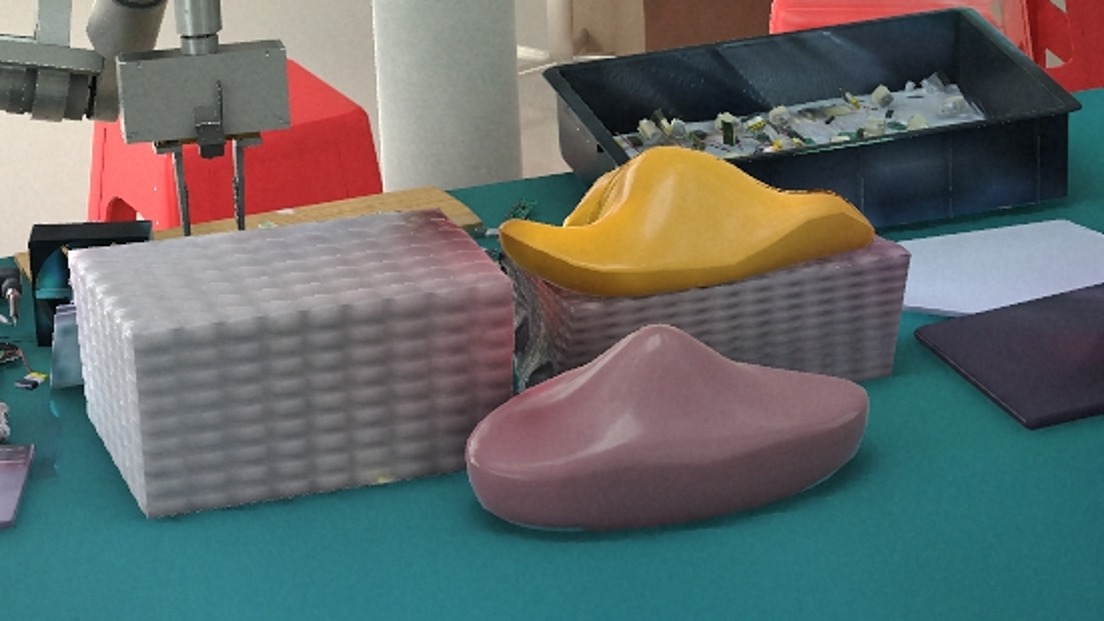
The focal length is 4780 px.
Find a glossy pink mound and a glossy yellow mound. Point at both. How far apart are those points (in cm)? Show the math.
Glossy pink mound: at (704, 443), depth ≈ 423.4 cm
Glossy yellow mound: at (738, 225), depth ≈ 445.9 cm
Offset across the image ≈ 20.2 cm
Depth offset = 445.9 - 423.4 = 22.5 cm
Total distance = √(offset across the image² + depth offset²) = √(20.2² + 22.5²) = 30.2 cm
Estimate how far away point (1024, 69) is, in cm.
497.6
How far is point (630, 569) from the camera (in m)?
4.181
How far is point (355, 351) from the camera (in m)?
4.311
